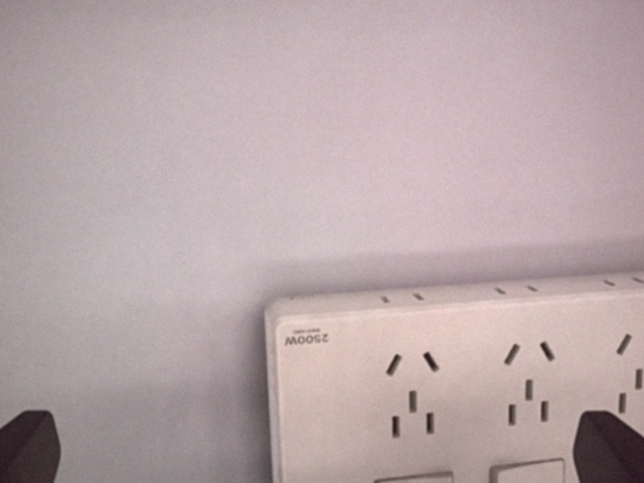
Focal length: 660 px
Is the spot at (130,230) on the gripper's line, within 40 mm? Reply YES or NO.
NO

need the TCP aimed at the spot at (91,92), camera frame up or down?
up

What's the lateral misalignment of the spot at (91,92) relative to the jaws (millimeters)?
left by 76

